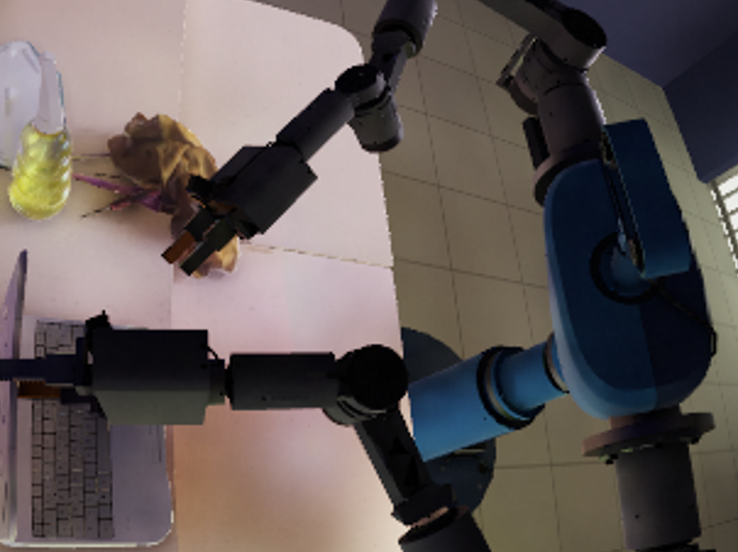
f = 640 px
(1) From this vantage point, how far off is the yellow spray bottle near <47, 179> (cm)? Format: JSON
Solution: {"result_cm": 66.6}
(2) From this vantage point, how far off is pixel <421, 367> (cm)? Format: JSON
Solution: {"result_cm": 153.4}
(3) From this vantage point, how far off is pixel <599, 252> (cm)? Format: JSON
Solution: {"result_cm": 70.6}
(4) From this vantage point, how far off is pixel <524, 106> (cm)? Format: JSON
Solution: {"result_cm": 97.0}
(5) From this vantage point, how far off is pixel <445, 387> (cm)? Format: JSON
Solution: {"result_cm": 118.4}
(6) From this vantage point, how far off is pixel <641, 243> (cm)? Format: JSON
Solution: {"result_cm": 50.2}
